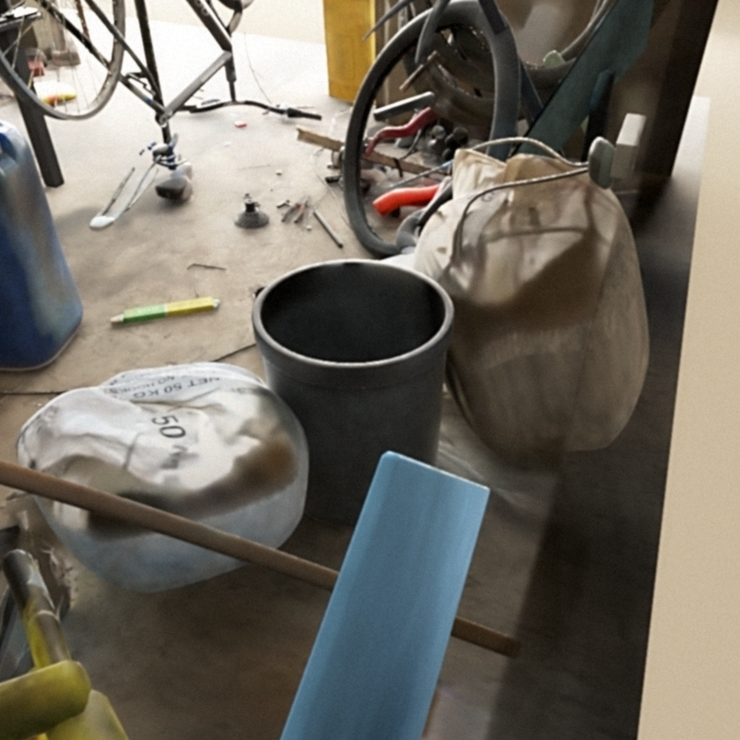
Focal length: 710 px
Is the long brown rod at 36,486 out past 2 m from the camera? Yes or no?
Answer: no
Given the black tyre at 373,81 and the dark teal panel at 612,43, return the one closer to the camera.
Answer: the dark teal panel
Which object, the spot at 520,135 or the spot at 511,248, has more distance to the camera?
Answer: the spot at 520,135
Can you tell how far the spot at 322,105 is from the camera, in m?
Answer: roughly 3.01 m
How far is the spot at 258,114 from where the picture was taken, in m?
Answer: roughly 2.92 m
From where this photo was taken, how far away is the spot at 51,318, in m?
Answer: roughly 1.59 m
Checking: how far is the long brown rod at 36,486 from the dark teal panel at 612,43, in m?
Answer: roughly 1.42 m
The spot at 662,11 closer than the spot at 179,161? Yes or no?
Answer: yes
